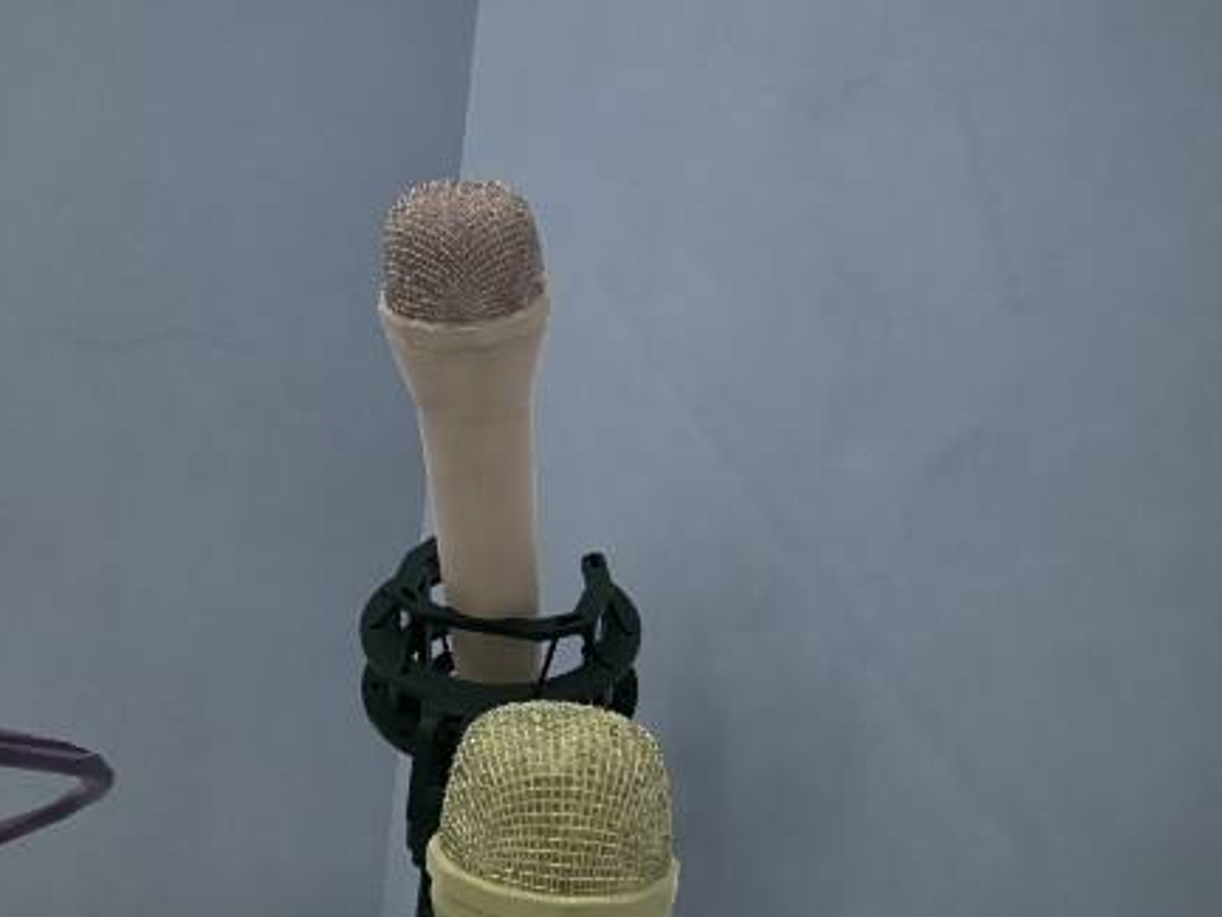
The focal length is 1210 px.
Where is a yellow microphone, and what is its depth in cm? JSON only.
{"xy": [568, 791], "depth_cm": 22.7}
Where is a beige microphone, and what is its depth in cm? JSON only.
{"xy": [447, 286], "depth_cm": 33.8}
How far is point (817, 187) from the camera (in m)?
0.430
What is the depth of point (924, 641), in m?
0.364
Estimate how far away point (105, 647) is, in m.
0.726
